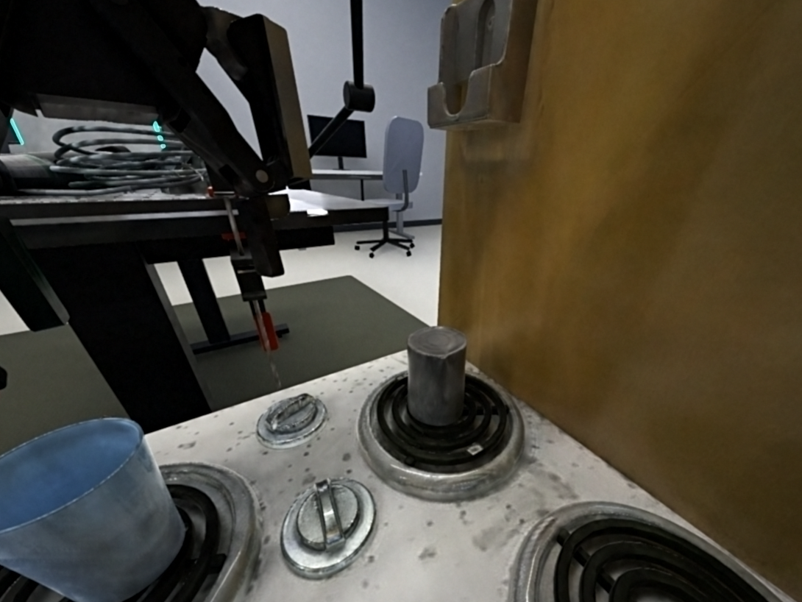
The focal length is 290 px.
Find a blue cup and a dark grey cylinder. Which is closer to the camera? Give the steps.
Blue cup: at (55, 514), depth ≈ 9.3 cm
Dark grey cylinder: at (435, 359), depth ≈ 18.7 cm
Comparison: 9.3 < 18.7
Closer to the camera: blue cup
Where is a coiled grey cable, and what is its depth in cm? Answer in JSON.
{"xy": [154, 171], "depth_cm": 29.7}
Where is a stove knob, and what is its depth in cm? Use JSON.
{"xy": [280, 419], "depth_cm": 22.3}
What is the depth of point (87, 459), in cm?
12.9
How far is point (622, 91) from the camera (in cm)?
15.2
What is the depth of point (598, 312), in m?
0.19
